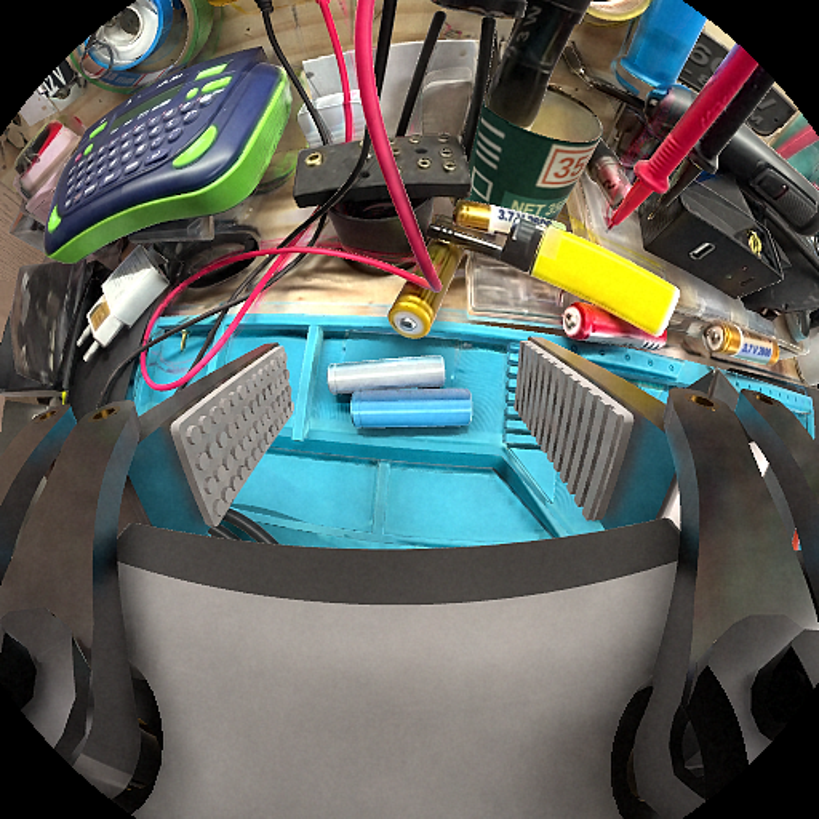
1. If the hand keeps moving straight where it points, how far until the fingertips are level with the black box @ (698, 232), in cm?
1.8 cm
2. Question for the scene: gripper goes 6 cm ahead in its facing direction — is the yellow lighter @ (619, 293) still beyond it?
no
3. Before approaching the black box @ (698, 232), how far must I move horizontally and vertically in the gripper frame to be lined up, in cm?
12.9 cm to the right; 6.3 cm up
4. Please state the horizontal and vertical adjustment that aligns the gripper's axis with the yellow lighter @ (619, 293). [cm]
9.1 cm to the right; 2.8 cm up
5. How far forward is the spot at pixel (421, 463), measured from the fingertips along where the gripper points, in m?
0.019 m
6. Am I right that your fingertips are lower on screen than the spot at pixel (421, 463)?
no
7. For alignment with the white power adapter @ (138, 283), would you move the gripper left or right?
left
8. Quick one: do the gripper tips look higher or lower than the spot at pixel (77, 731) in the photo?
higher
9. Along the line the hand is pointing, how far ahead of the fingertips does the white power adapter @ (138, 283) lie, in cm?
4.9 cm
